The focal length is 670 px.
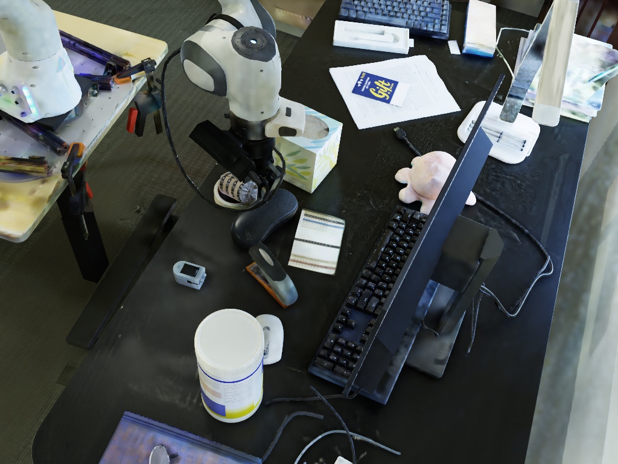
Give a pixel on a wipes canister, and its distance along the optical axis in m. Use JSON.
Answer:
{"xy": [248, 394], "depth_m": 1.093}

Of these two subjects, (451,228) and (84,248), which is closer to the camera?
(451,228)

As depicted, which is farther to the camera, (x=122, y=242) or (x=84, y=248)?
(x=122, y=242)

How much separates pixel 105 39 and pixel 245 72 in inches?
33.46

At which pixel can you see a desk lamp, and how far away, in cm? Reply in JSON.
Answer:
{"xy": [551, 51], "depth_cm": 127.0}

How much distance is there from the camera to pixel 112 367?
3.972 ft

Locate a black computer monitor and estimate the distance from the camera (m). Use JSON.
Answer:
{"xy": [463, 269], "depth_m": 1.108}

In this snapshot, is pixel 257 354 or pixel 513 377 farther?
pixel 513 377

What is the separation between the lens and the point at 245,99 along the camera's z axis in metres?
1.076

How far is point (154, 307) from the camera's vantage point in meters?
1.291

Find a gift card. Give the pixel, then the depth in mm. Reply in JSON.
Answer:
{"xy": [371, 81], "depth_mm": 1736}

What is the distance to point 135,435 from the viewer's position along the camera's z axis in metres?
1.087

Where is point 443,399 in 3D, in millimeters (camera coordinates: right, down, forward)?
(247, 306, 1222)

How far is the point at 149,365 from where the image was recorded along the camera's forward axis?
1219 millimetres

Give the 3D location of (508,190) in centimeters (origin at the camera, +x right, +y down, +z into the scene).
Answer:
(46.2, -9.7, 154.9)

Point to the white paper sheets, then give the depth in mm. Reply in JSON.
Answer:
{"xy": [422, 103], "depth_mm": 1705}

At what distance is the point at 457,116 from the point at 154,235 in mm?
1042

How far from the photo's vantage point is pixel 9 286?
2.124 metres

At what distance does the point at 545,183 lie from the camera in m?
1.570

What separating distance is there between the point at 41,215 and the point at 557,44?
1082mm

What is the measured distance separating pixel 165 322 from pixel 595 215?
4.142 ft

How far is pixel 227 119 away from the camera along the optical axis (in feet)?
8.704
